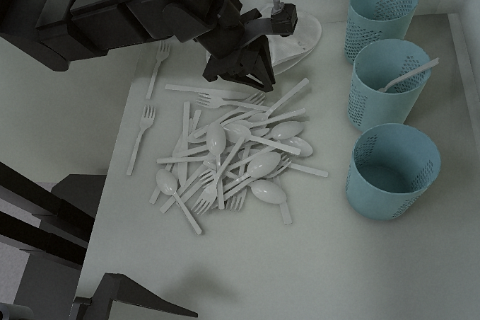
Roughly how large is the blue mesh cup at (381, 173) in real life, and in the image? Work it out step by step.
Actual size ~ 12.7 cm
Edges: (351, 206), (422, 132)
Apparent size = sqrt((422 - 351)**2 + (206 - 132)**2) = 103 px
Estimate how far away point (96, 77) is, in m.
0.930
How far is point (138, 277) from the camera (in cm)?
51.6
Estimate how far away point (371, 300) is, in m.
0.439
